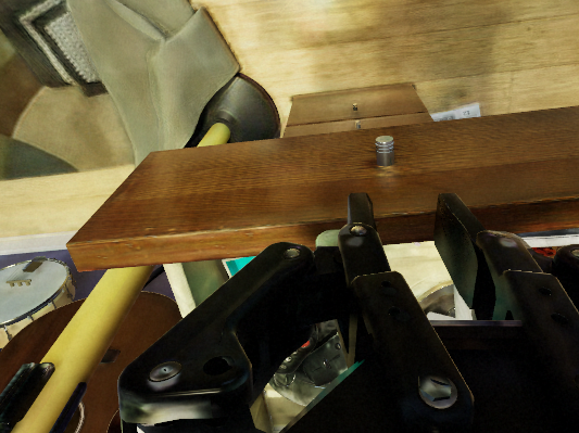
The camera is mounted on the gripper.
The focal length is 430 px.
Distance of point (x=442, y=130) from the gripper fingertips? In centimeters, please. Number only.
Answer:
14.9
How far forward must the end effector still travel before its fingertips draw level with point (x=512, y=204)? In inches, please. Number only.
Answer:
1.5
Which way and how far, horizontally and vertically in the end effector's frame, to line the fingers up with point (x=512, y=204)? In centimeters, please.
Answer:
6.1 right; 1.2 down
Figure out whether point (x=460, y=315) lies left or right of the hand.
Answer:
right
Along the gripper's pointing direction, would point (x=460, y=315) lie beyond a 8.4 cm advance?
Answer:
Yep.
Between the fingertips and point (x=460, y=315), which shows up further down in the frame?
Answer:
Point (x=460, y=315).
